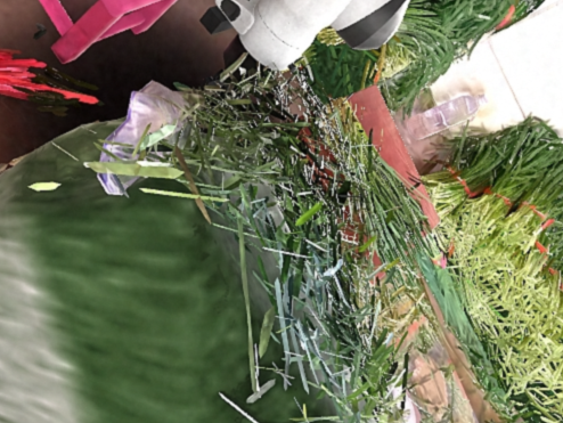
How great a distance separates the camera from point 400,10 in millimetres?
981

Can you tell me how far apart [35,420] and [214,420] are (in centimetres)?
26.0

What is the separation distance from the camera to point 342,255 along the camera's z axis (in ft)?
2.822

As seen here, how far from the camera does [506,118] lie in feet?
6.981

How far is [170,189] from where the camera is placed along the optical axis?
649 mm

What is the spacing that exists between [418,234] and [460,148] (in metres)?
0.658

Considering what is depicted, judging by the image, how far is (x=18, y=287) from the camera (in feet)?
2.600

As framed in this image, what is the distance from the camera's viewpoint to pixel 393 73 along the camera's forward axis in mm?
1814

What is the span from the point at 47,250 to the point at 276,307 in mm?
241

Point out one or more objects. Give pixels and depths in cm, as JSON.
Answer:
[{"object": "water bottle", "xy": [462, 111], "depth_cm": 209.4}, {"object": "pink plastic stool", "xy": [114, 3], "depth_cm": 121.9}, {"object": "white box", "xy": [557, 68], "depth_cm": 200.1}]

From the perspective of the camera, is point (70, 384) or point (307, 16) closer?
point (70, 384)

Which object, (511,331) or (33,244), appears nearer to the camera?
(33,244)

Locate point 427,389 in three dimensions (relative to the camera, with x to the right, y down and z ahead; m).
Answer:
(0.371, 0.450, 1.869)

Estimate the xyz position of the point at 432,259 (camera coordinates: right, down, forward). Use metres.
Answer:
(0.428, 0.135, 2.078)

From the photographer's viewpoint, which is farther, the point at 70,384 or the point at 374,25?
the point at 374,25

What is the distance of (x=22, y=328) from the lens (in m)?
0.805

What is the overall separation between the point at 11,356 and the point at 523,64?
5.468 feet

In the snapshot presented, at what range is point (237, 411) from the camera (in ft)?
2.253
